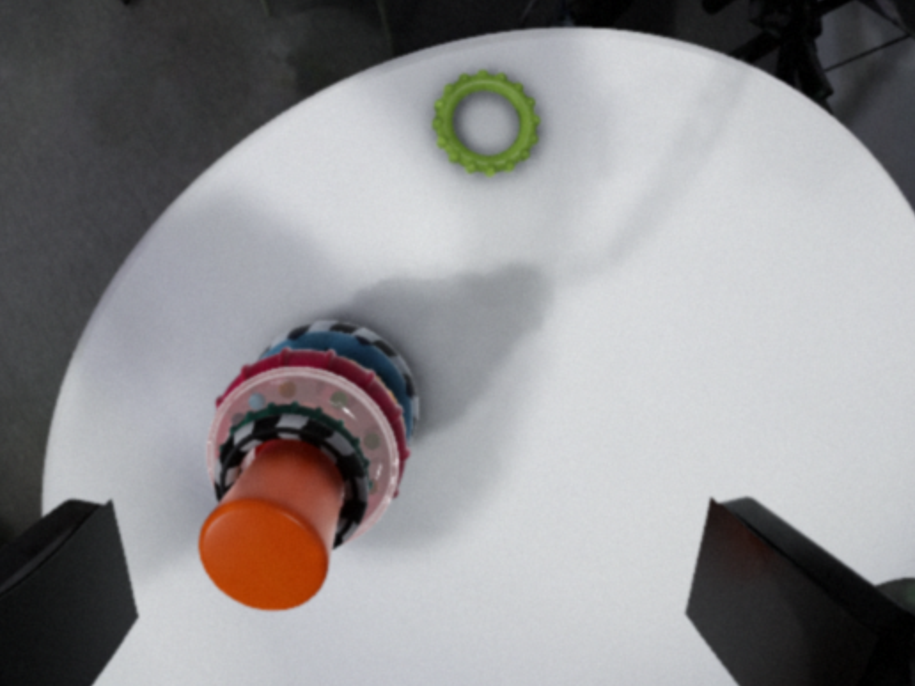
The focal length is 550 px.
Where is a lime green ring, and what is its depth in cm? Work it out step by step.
Position in the image: (469, 163)
Edge pixels: (434, 114), (535, 131)
Apparent size = sqrt((535 - 434)**2 + (131 - 114)**2) = 102 px
Physical size ~ 6.2 cm
Depth = focal length * physical size / apparent size = 550 * 6.2 / 102 = 33.4 cm
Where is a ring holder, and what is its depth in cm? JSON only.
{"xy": [261, 523], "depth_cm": 14.4}
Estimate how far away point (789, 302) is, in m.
0.334
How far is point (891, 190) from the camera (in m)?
0.331
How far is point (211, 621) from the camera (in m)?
0.343
